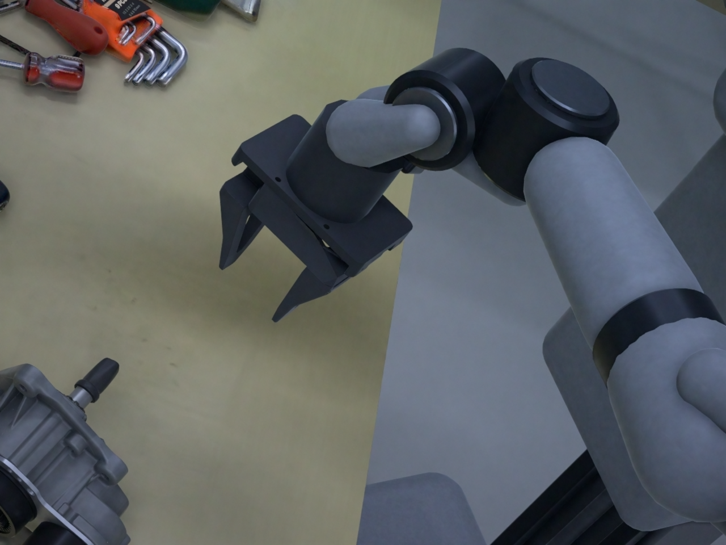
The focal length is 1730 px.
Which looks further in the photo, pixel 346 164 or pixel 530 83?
pixel 346 164

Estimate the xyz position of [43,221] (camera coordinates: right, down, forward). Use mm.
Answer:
(-228, -37, 1234)

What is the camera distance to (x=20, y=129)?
1.272 m

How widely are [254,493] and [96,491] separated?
145mm

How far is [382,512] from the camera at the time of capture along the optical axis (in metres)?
1.851

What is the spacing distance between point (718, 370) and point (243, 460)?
0.500 meters

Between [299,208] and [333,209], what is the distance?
20 millimetres

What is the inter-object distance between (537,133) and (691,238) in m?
0.259

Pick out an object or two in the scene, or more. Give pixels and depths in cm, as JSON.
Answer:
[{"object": "small red handled screwdriver", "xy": [70, 71], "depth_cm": 129.0}]

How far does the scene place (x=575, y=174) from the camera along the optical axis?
87.5 centimetres

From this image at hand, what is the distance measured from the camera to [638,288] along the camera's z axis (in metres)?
0.818

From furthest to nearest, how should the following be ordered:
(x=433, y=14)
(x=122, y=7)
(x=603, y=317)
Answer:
(x=433, y=14)
(x=122, y=7)
(x=603, y=317)

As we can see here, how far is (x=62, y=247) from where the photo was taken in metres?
1.227

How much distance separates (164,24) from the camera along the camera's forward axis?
4.562ft

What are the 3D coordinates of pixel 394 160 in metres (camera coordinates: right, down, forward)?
(0.018, -0.065, 0.998)

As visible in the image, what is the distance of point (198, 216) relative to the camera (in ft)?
4.240

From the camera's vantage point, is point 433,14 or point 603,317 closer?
point 603,317

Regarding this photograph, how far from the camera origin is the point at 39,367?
3.819 feet
